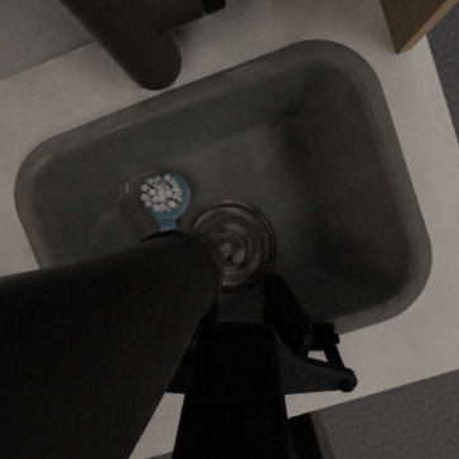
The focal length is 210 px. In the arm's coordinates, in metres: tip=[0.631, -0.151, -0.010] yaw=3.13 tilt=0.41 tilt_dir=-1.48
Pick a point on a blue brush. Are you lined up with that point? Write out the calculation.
Blue brush: at (160, 188)
Spot straight below the gripper: (243, 264)
Offset right in the picture ≈ -0.070 m
Offset up in the picture ≈ 0.068 m
Picture right, in the arm's axes = (cos(yaw), sin(yaw)) = (cos(3.13), sin(3.13)) = (-1.000, 0.012)
Picture up, in the arm's axes = (-sin(yaw), cos(yaw)) = (-0.012, -1.000)
Move = offset right × picture right + offset up × picture up = -0.070 × (-1.000, 0.012) + 0.068 × (-0.012, -1.000) = (0.069, -0.069) m
Goal = tip + move = (0.631, -0.151) + (0.069, -0.069) = (0.700, -0.220) m
Length of the move = √(0.069² + (-0.069)²) = 0.098 m
Lined up (within 0.02 m)? 0.098 ≥ 0.02, so no
